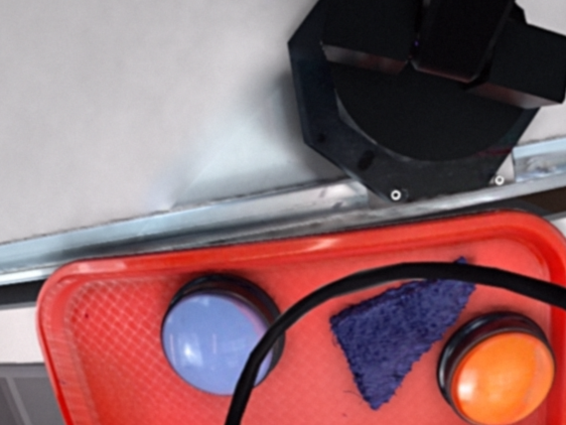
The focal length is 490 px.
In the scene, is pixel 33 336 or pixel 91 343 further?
pixel 33 336

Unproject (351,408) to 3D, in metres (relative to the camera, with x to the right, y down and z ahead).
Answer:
(0.046, 0.137, 0.318)

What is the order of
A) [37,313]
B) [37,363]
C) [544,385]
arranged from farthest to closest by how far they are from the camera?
[37,363] > [37,313] > [544,385]

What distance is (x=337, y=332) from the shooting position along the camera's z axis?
0.975 ft

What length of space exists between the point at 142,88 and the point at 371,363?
0.776ft

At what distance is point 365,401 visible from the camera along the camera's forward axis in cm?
31.2

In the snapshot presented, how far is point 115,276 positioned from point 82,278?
1.00 inches

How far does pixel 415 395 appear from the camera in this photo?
1.022 feet

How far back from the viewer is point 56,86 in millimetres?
325

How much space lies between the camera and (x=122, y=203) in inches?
12.98

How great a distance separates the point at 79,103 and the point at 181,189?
0.327 ft

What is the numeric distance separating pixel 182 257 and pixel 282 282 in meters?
0.066

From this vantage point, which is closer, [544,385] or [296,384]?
[544,385]

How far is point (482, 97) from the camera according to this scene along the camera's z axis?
0.700 ft

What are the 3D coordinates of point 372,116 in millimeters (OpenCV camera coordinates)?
(42, -45, 223)

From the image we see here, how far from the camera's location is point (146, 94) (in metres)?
0.315

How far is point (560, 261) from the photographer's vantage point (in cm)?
27.0

